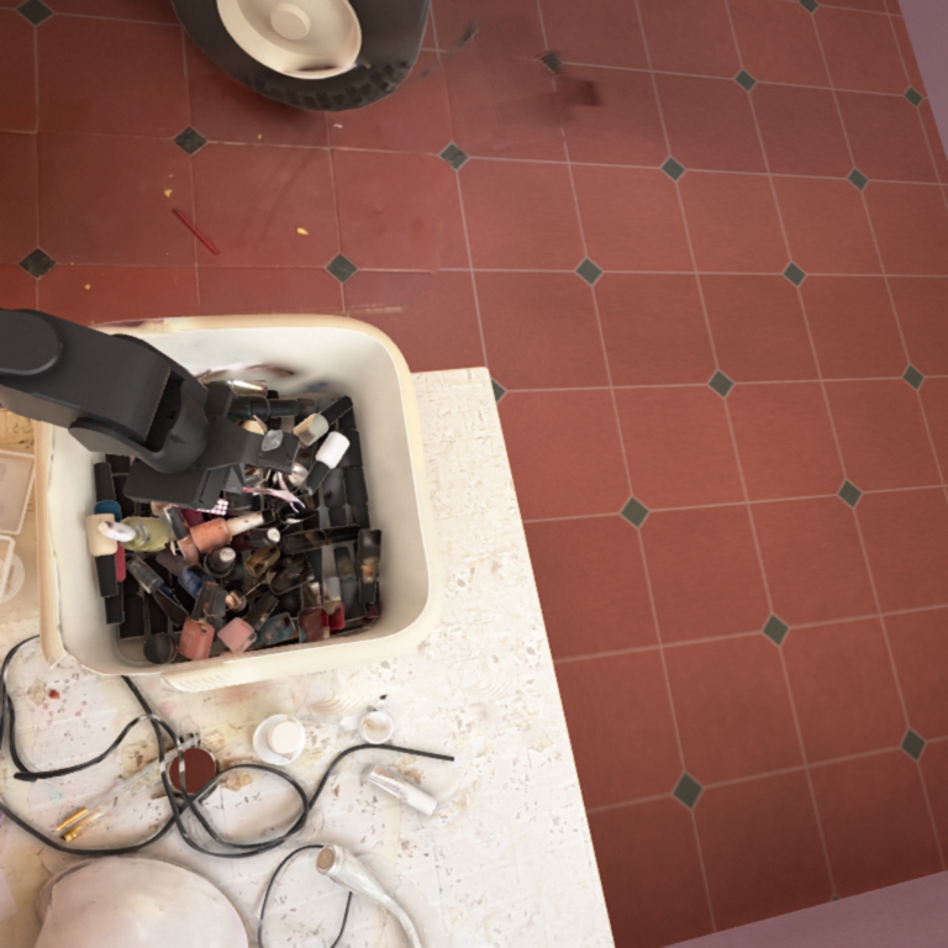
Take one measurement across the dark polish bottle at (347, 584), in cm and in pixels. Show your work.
Actual span ≈ 7.7 cm
Opposite edges: (339, 546), (355, 619)
Span in pixels = sqrt((355 - 339)^2 + (619 - 546)^2) = 75 px
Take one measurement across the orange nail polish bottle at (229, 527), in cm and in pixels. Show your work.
Actual span ≈ 8.0 cm
Opposite edges: (193, 541), (272, 511)
Span in pixels = sqrt((272 - 193)^2 + (541 - 511)^2) = 85 px
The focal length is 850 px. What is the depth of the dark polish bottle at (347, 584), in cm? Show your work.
Depth = focal length * actual span / span in pixels = 850 * 7.7 / 75 = 87.3 cm
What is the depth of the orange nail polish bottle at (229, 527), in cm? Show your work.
Depth = focal length * actual span / span in pixels = 850 * 8.0 / 85 = 80.0 cm
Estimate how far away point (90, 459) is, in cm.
83.1
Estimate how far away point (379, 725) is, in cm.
85.0
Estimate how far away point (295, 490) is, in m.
0.872
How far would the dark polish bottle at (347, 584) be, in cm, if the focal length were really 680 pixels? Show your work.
Depth = focal length * actual span / span in pixels = 680 * 7.7 / 75 = 69.8 cm
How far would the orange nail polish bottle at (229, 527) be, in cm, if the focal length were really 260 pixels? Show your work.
Depth = focal length * actual span / span in pixels = 260 * 8.0 / 85 = 24.5 cm
